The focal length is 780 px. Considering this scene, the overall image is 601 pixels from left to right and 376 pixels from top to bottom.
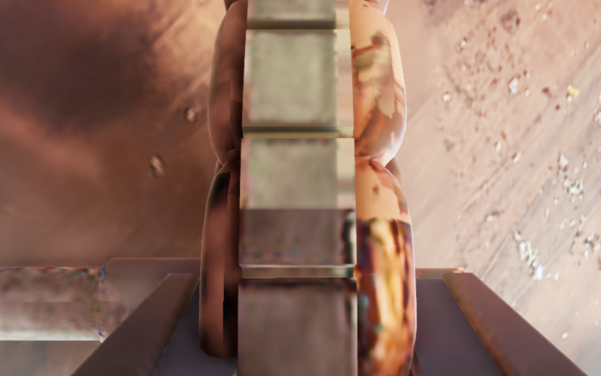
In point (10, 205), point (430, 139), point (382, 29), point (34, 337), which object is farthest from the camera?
point (430, 139)

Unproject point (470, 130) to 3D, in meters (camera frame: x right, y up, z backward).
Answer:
(0.054, 0.018, -0.250)

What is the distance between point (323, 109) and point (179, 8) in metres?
0.12

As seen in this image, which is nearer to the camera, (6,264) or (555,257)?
(6,264)

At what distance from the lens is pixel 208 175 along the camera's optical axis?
0.20 m

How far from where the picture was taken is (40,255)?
181mm

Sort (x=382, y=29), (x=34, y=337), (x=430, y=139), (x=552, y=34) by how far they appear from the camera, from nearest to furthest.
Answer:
(x=382, y=29) < (x=34, y=337) < (x=430, y=139) < (x=552, y=34)

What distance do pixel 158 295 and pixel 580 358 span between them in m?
0.25

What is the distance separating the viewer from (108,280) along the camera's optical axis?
13.5cm

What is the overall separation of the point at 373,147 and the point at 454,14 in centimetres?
16.7

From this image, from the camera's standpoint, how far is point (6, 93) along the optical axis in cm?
17.2

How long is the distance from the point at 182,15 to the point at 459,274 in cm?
11.3

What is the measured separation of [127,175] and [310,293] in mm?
122

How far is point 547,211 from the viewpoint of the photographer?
10.90 inches

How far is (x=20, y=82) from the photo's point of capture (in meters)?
0.17

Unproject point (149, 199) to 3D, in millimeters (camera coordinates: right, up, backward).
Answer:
(-37, -3, -194)

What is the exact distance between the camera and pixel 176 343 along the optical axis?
83 millimetres

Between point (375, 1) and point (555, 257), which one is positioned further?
point (555, 257)

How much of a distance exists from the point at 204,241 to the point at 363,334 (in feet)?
0.06

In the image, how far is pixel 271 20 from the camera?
3.53 inches

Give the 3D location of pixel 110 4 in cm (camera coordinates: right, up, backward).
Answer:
(-4.4, 4.2, -18.2)

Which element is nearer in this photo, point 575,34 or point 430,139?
point 430,139

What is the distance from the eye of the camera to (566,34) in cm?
26.8
